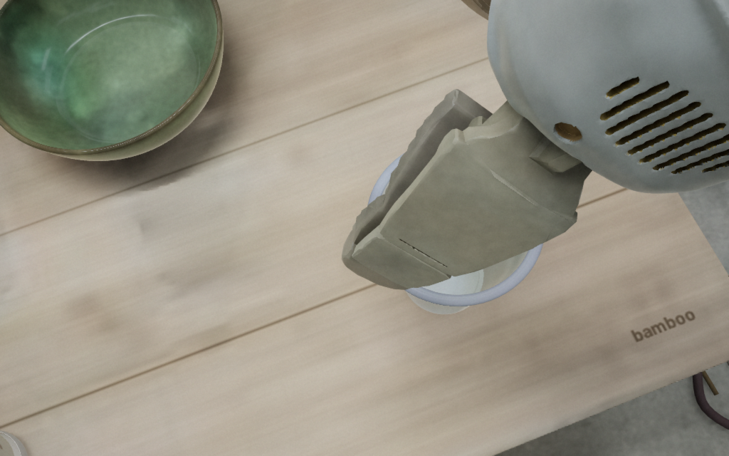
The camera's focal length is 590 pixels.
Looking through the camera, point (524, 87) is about 13.4 centimeters away.
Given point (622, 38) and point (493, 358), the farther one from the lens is point (493, 358).
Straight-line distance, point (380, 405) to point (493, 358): 9.1 centimeters.
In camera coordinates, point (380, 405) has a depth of 42.9 centimeters.
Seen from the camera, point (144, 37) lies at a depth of 53.9 centimeters.
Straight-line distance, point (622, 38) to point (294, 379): 37.5 centimeters.
